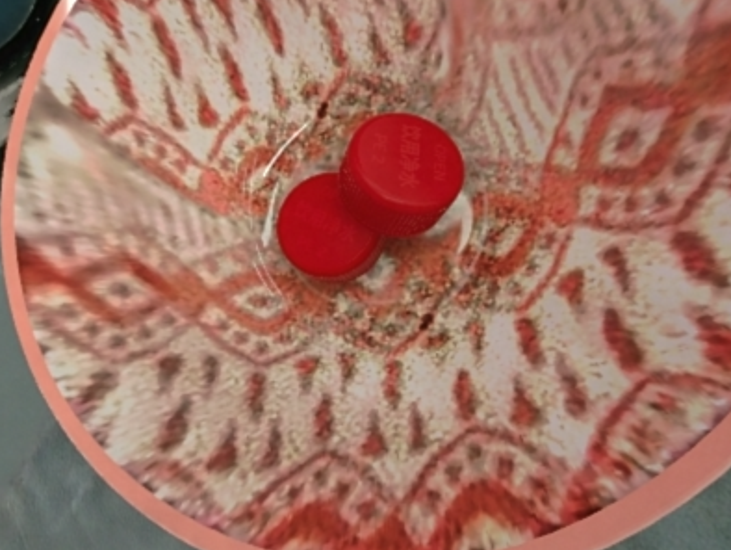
How far away from the viewer does pixel (540, 69) sit?
=> 7.4 cm
Depth to pixel (496, 88), please.
=> 8.4 cm
Pixel (290, 376) is how far from the camera?
=> 7.9 cm
In this picture, how far from the camera is pixel (679, 409)?
=> 4.0 cm
In three-dimensional space, how far apart are pixel (290, 376) and pixel (540, 69)?
=> 8.4 cm
Find the distance between pixel (422, 222) and the camera.
=> 8.0 cm
